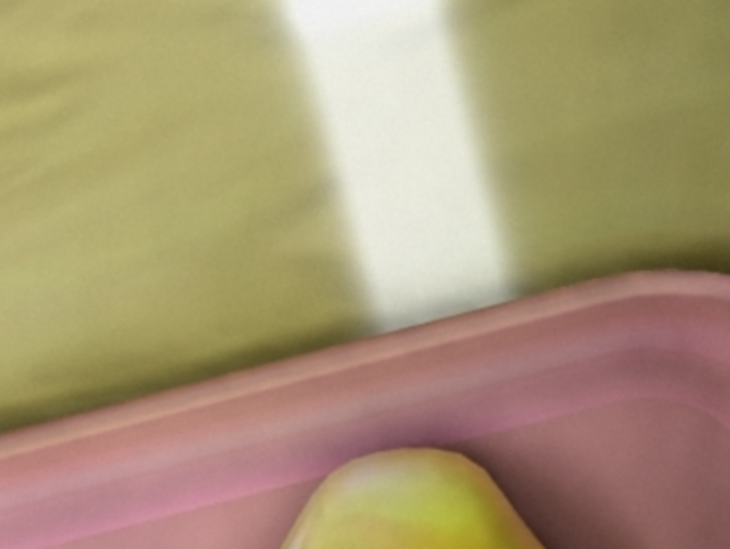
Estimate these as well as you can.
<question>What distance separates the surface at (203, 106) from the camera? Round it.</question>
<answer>0.16 meters</answer>
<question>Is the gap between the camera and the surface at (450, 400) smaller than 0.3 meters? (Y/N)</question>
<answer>Y</answer>
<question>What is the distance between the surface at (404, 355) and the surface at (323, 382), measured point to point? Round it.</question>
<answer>0.01 meters</answer>
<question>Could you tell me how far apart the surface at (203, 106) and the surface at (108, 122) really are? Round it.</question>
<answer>0.01 meters</answer>
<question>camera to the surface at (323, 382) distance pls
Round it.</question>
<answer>0.15 meters</answer>
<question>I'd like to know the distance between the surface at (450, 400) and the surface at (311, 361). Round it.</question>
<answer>0.02 meters</answer>
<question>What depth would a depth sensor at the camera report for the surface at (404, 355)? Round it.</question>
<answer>0.15 meters</answer>
